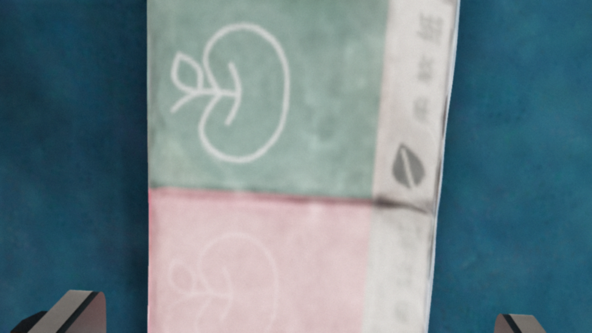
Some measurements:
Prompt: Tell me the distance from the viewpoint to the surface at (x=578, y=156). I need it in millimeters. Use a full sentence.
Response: As far as I can tell, the surface at (x=578, y=156) is 211 millimetres from the camera.

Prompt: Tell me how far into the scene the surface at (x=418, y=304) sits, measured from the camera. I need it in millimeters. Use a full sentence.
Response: The depth of the surface at (x=418, y=304) is 176 millimetres.

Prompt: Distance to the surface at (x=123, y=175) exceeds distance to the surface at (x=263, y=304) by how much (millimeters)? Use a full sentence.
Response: The additional distance from the camera to the surface at (x=123, y=175), beyond the surface at (x=263, y=304), is 40 millimetres.

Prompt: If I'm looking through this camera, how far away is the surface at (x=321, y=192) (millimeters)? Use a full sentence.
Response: The image puts the surface at (x=321, y=192) at a depth of 172 millimetres.

